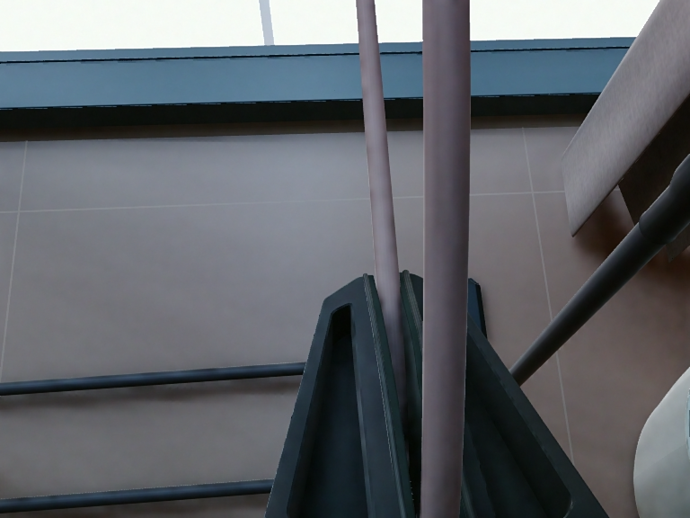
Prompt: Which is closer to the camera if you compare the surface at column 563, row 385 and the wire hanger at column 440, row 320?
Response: I'd say the wire hanger at column 440, row 320.

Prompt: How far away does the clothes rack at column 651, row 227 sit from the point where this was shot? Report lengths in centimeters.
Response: Around 45.8 centimetres.

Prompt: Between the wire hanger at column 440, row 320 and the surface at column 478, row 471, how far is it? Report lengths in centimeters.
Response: About 2.7 centimetres.

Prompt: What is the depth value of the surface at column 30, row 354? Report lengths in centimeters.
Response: About 107.9 centimetres.

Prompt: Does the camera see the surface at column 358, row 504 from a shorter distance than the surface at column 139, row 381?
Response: yes

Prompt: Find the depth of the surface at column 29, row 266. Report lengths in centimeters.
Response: Maybe 112.5 centimetres.

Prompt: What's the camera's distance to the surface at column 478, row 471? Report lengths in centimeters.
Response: 8.3 centimetres, roughly.

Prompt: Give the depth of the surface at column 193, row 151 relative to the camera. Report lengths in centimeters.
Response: The depth is 119.7 centimetres.

